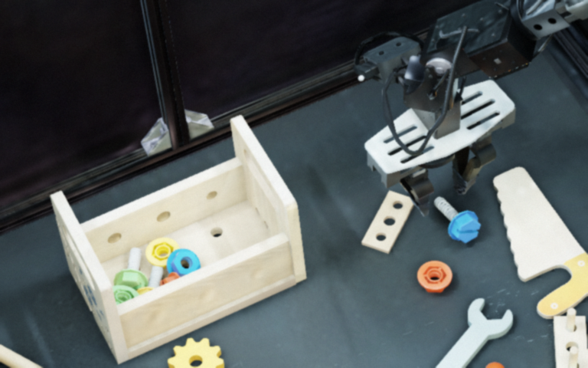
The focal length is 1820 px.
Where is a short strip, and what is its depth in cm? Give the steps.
Pixel: (383, 212)
Opposite edges: (375, 215), (401, 229)
Span in pixels = √((401 - 375)² + (229 - 215)²) = 30 px
Real span ≈ 3.0 cm
Distance = focal length × real span / span in pixels = 1820 × 3.0 / 30 = 182.0 cm
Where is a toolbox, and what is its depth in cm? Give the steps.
Pixel: (266, 254)
Opposite edges: (76, 283), (287, 188)
Span in pixels = √((287 - 76)² + (283 - 188)²) = 231 px
Real span ≈ 22.8 cm
Distance = focal length × real span / span in pixels = 1820 × 22.8 / 231 = 179.6 cm
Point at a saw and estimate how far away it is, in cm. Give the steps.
Pixel: (552, 243)
Opposite edges: (513, 253), (565, 225)
Span in pixels = √((565 - 513)² + (253 - 225)²) = 59 px
Real span ≈ 6.3 cm
Distance = focal length × real span / span in pixels = 1820 × 6.3 / 59 = 194.3 cm
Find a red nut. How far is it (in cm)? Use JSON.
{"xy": [441, 269], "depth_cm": 179.8}
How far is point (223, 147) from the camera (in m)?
1.92
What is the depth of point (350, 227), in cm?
185.0
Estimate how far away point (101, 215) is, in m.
1.79
